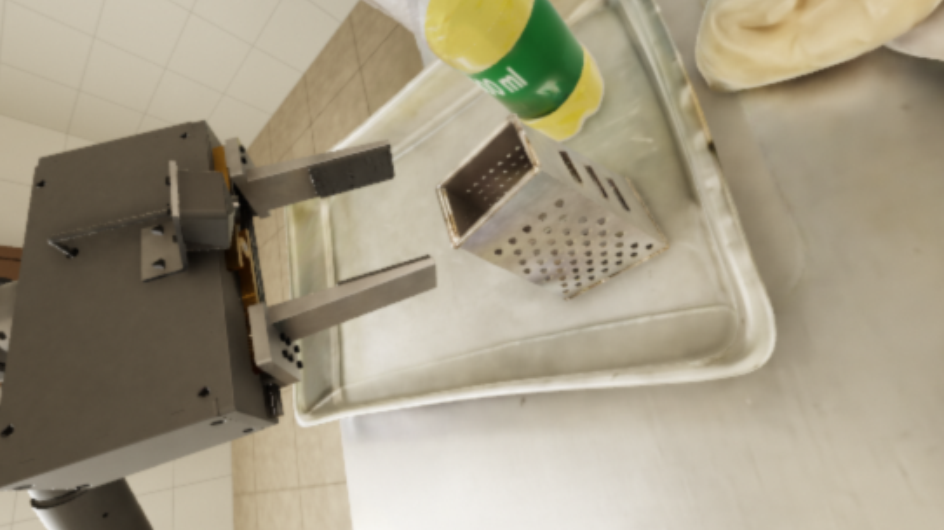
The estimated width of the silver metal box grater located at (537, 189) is 8.5 centimetres.
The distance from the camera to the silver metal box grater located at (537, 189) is 19.4 centimetres.
